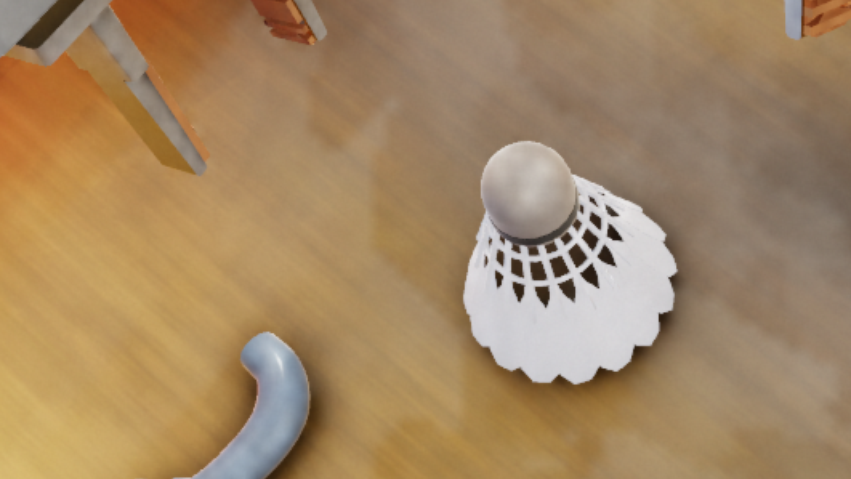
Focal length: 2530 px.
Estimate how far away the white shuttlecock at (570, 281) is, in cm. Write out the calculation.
Physical size ≈ 5.9 cm
Edges: (555, 377), (586, 181)
Size in the image = sqrt((586 - 555)^2 + (377 - 181)^2) = 198 px
Distance from the camera = focal length * physical size / size in the image = 2530 * 5.9 / 198 = 75.4 cm
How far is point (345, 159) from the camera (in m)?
0.794
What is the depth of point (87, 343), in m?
0.789
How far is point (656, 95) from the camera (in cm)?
77.5
